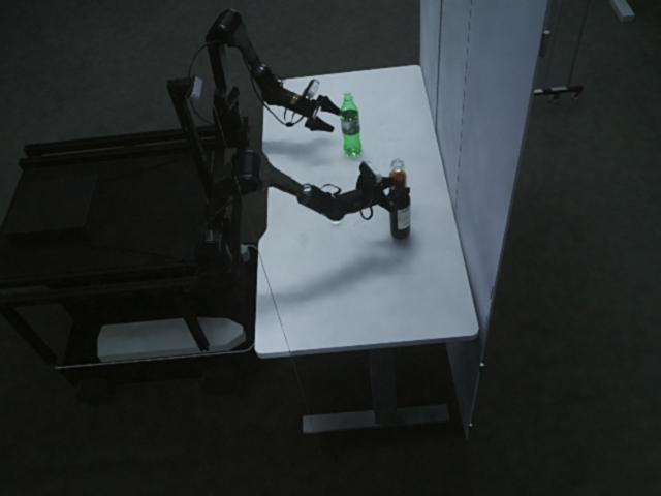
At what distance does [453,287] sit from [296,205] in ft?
1.882

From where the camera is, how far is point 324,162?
210.0 centimetres

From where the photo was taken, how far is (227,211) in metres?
3.040

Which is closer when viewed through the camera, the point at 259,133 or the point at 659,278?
the point at 659,278

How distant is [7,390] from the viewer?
2.536m

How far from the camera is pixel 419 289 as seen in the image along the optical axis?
174.2cm

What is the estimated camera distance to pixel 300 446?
2.268 metres

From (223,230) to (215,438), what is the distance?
0.774 meters

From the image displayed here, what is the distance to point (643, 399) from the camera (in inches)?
88.68

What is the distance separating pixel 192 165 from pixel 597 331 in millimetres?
1663

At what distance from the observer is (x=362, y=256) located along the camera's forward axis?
6.020 feet

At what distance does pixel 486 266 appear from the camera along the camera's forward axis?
1.515 m

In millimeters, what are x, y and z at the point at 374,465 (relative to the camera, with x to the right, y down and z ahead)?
(155, 766, 2199)

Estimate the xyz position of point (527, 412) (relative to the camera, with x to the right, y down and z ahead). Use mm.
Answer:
(714, 597, 2264)

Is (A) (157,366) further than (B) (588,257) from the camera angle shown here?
No

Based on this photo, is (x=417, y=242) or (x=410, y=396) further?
(x=410, y=396)

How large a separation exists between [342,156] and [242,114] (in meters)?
1.551
